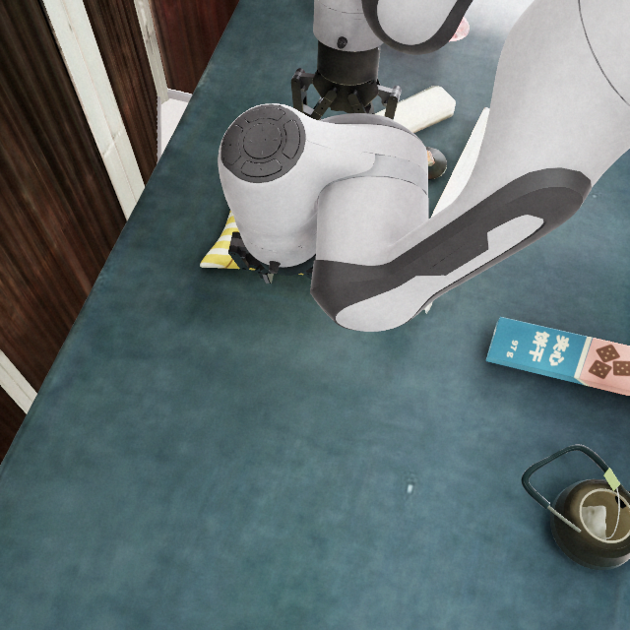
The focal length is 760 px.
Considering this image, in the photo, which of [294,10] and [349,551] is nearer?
[349,551]

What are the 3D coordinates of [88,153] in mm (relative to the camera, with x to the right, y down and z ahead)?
(-433, -309, 1451)

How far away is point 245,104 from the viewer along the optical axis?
1.135m

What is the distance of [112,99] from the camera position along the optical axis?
144.6cm

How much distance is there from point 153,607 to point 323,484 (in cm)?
22.2

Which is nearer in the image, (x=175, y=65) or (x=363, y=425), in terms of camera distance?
(x=363, y=425)

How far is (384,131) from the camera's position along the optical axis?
24.82 inches

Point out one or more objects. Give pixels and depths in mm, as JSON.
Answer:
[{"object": "dark round pot", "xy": [593, 548], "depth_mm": 773}]

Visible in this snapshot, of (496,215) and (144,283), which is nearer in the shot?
(496,215)

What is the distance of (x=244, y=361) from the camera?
3.061 feet

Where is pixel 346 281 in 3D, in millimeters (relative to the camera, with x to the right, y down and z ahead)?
(24, -27, 596)

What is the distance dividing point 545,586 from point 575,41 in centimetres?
58.6

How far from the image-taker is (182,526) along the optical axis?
2.751ft

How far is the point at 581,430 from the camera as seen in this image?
0.886m

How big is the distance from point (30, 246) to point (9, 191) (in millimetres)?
127

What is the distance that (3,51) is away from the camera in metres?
1.119

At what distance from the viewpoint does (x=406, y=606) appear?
79.6 cm

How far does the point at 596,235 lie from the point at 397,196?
507mm
